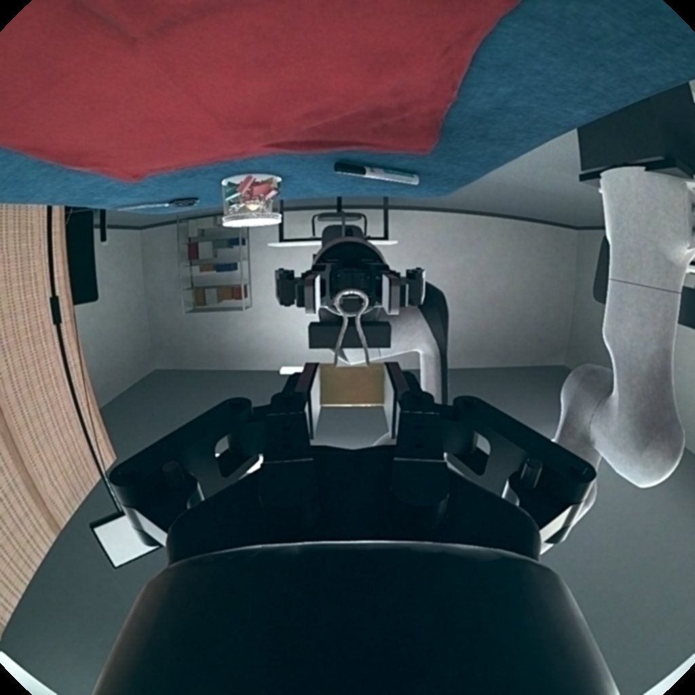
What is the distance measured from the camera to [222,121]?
0.220m

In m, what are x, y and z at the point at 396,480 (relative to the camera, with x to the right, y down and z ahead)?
(0.010, 0.027, 0.061)

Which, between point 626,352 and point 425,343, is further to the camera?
point 425,343

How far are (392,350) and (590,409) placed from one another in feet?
0.992

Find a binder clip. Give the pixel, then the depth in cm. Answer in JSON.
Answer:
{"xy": [354, 391], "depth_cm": 15.6}

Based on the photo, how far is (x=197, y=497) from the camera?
76 millimetres

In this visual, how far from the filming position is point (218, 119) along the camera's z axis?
0.711ft

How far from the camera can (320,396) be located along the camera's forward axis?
0.509 ft

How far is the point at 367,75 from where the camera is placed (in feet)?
0.535

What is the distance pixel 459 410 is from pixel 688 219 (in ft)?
1.289

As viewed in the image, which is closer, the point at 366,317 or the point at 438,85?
the point at 438,85

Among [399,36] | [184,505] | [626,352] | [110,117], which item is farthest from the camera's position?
[626,352]

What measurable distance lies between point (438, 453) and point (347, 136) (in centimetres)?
33.0

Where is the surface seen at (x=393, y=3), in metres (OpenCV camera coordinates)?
(0.022, -0.165, 0.090)

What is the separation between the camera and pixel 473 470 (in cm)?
10.1

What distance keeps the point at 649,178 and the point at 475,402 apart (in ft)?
1.236

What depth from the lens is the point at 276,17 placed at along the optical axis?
0.099 metres

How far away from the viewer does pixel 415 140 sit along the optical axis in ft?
0.955
